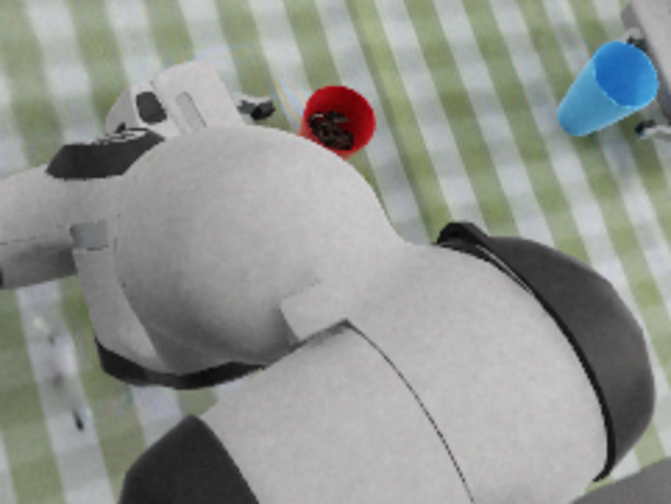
[request] dist the surface at (647, 260) to the blue cup seen at (608, 90)? Measure in cm.
[reply] 18.8
[request] dist the surface at (357, 285) to the red cup seen at (346, 98)? Measure in cm.
[reply] 56.0
[request] dist the surface at (1, 424) to the surface at (274, 182)? Measure in cm.
[reply] 53.2
[request] dist the surface at (62, 394) to the surface at (655, 316)? Measure in cm.
[reply] 58.6
[request] Give the range difference of the blue cup seen at (608, 90) relative to the surface at (62, 394). Measure in cm.
[reply] 19.4
[request] Is the surface at (338, 57) in front of the surface at (357, 285), as seen from the camera?
[reply] No
[request] The red cup seen at (346, 98) or the surface at (274, 182), farther from camera?
[reply] red cup seen at (346, 98)
